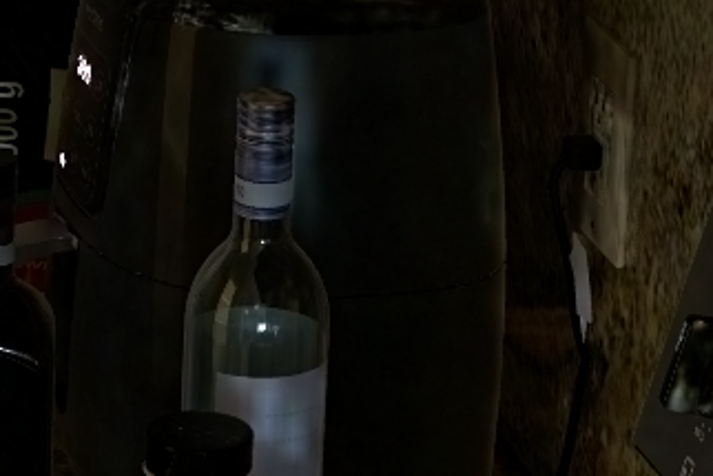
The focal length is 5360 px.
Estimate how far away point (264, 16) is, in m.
2.855
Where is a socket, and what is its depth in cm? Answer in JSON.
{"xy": [607, 54], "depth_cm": 293.1}
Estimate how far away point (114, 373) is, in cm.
292.7
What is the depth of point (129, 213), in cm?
289.3
